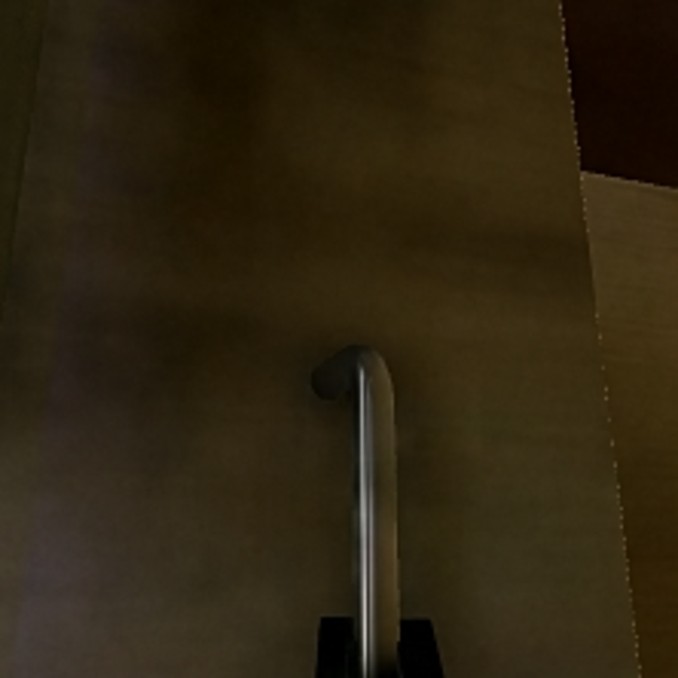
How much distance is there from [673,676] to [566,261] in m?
0.249

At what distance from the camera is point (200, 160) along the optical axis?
0.216 metres

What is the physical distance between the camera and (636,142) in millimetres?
1029

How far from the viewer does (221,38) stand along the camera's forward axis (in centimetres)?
22.6

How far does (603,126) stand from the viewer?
3.340 ft

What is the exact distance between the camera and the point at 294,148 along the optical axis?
8.88 inches

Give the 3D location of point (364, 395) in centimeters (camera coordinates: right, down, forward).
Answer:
(0.5, 1.0, 18.3)

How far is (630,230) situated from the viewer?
0.479 m

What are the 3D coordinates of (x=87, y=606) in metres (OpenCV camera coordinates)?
(-0.046, 0.047, 0.185)

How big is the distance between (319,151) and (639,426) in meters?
0.277

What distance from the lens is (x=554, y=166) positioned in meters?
0.252

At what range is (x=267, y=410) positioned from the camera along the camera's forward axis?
206 millimetres

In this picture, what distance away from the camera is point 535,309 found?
23.7 centimetres

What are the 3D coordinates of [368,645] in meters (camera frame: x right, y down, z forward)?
(0.005, 0.051, 0.171)
